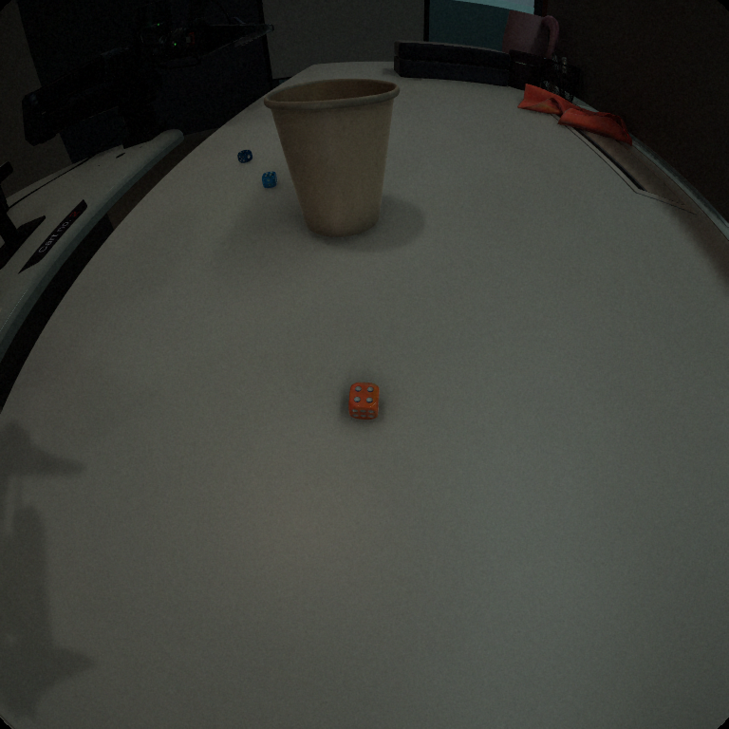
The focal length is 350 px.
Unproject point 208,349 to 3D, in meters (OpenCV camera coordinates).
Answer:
(-0.082, -0.008, 0.170)

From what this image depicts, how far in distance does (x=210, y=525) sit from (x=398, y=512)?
2.95 inches

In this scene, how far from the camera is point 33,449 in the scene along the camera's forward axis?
0.136 meters

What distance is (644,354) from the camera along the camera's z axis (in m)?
0.159

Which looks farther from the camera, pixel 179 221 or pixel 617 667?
pixel 179 221

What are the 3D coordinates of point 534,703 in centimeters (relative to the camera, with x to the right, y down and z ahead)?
(6.3, 12.5, 7.4)

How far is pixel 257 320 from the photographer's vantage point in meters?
0.180

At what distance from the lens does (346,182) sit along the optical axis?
18.2 centimetres

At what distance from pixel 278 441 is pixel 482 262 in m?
0.157

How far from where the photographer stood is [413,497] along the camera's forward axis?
0.126 meters

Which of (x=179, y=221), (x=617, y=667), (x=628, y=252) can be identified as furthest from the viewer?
(x=179, y=221)

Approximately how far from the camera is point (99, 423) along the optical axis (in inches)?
5.75

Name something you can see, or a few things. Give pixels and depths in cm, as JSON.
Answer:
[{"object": "brown paper cup", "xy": [314, 132], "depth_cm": 15.3}, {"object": "hatch cover", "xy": [607, 143], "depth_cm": 38.5}, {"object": "orange cloth", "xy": [591, 120], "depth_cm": 39.7}, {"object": "black pen holder", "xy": [572, 94], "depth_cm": 54.4}, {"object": "orange die", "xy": [360, 392], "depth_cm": 14.0}, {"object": "dark case", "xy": [487, 56], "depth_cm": 53.3}]

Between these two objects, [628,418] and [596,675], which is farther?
[628,418]

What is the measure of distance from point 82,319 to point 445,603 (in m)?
0.274

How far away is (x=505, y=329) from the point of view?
6.74 inches

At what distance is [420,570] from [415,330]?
0.361ft

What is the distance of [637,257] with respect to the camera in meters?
0.211
